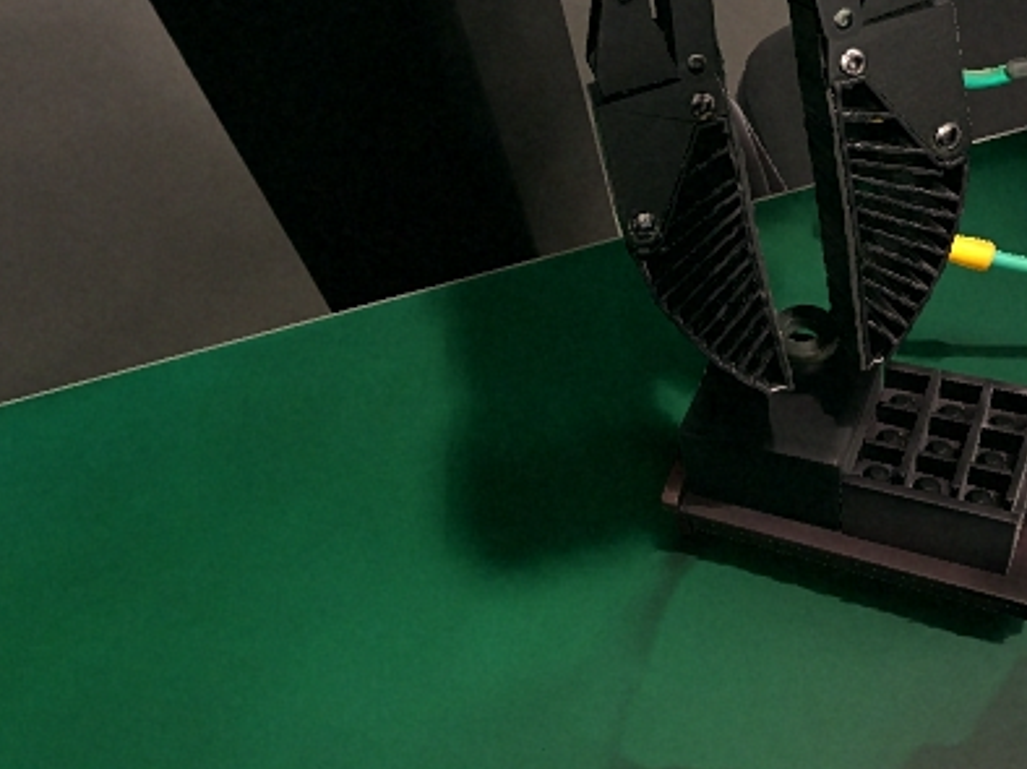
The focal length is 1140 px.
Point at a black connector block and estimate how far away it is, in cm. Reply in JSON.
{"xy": [963, 504], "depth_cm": 25.8}
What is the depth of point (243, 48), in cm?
53.8
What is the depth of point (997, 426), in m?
0.267
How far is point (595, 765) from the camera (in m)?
0.295
